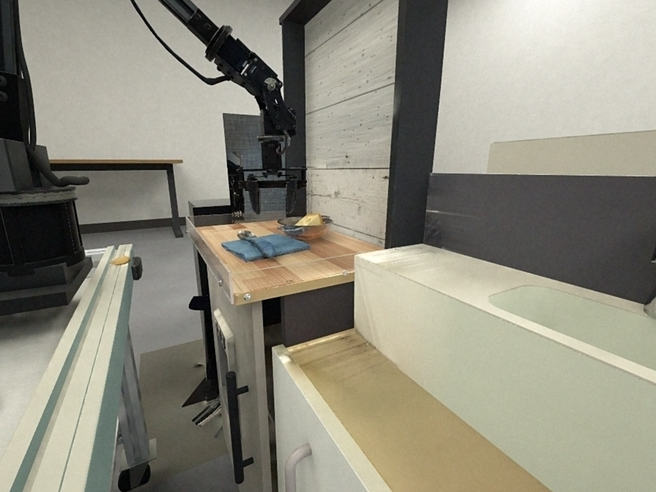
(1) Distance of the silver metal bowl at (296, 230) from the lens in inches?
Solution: 18 in.
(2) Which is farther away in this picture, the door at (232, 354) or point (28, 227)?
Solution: The door at (232, 354).
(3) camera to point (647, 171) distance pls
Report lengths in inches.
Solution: 24 in.
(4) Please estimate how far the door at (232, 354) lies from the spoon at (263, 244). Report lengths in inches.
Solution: 7 in.
